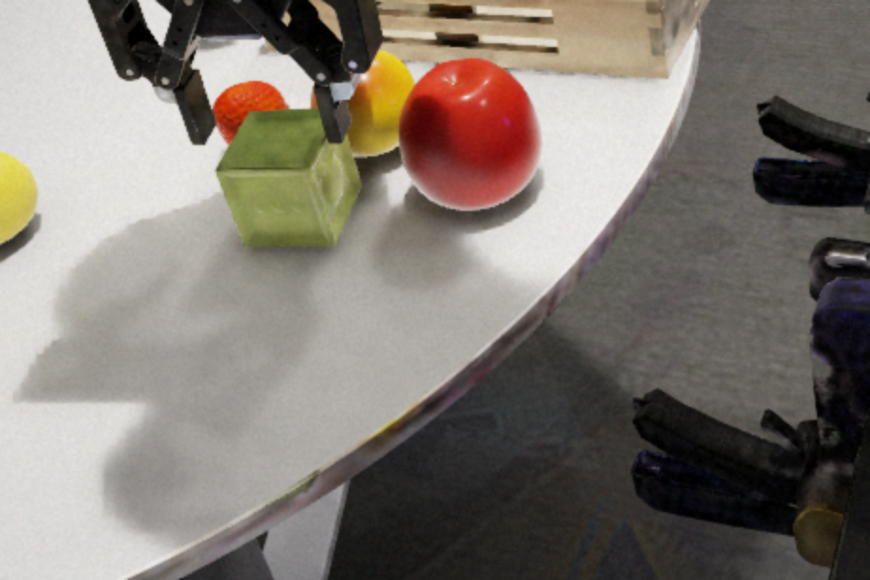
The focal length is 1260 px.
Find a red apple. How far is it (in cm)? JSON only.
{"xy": [481, 149], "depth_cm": 63.0}
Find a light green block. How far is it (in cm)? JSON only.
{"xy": [272, 189], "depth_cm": 65.5}
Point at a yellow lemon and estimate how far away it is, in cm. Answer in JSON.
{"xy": [4, 191], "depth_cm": 71.0}
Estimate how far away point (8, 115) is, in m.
0.87
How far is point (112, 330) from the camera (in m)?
0.65
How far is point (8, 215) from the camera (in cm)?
71.2
